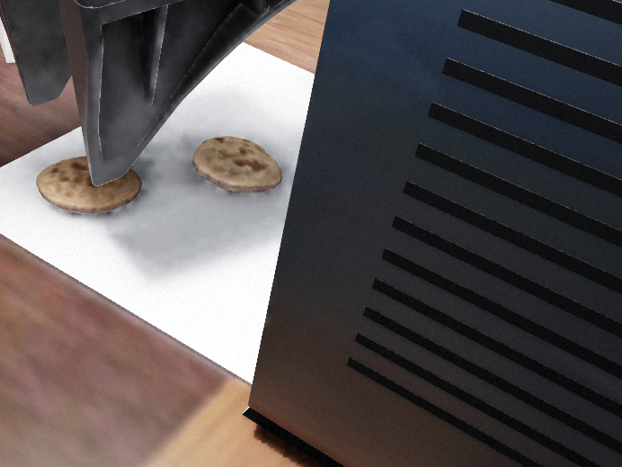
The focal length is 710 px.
larger camera distance the surface at (x=310, y=8) or the round cookie at (x=237, y=165): the surface at (x=310, y=8)
the surface at (x=468, y=213) depth from viewpoint: 14 centimeters
measured depth of the surface at (x=129, y=32): 22 centimeters
the surface at (x=289, y=304) range from camera: 18 centimeters
depth at the surface at (x=484, y=27): 12 centimeters
depth diff the surface at (x=324, y=460) - the surface at (x=604, y=443): 6 centimeters
